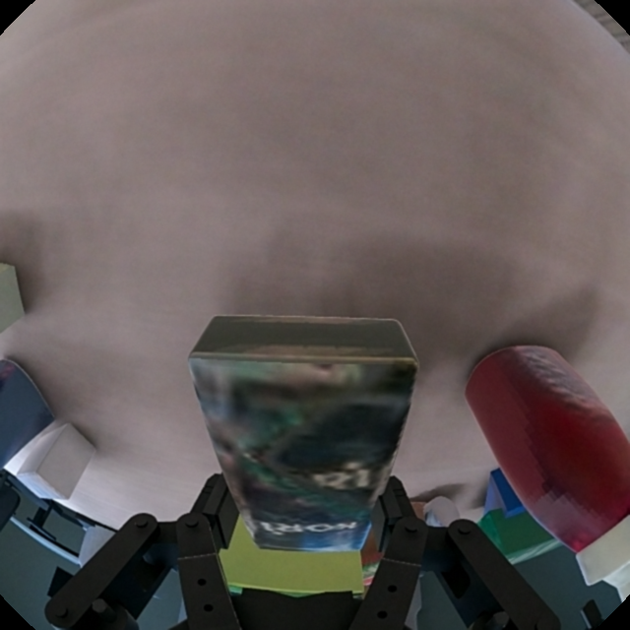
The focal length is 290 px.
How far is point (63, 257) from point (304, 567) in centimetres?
29.2

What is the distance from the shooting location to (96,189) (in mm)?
102

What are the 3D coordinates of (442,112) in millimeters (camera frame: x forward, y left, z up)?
(92, -53, 84)

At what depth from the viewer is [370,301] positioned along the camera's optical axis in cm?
13.1

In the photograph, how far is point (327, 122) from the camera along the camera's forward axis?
96 millimetres

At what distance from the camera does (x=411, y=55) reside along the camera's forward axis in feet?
0.263

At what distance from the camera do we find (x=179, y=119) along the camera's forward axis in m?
0.092

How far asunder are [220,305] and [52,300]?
0.118 m

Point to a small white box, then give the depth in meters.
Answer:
[65, 459], 0.159 meters

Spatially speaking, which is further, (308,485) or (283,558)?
(283,558)

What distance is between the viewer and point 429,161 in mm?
102

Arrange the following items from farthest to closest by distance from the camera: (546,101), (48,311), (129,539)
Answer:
(48,311)
(546,101)
(129,539)

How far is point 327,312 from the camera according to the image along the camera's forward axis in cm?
13.4

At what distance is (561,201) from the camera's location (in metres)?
0.105

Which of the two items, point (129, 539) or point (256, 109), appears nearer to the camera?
point (129, 539)

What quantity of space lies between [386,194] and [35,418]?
0.998 feet

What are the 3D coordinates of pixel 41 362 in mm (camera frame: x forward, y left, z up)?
(151, 211, -37)

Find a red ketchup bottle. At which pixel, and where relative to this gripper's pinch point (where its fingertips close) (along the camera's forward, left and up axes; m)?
(562,464), offset (-0.046, -0.103, 0.021)

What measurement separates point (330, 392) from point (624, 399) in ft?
1.262

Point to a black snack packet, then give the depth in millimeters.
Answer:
(279,396), 70 millimeters
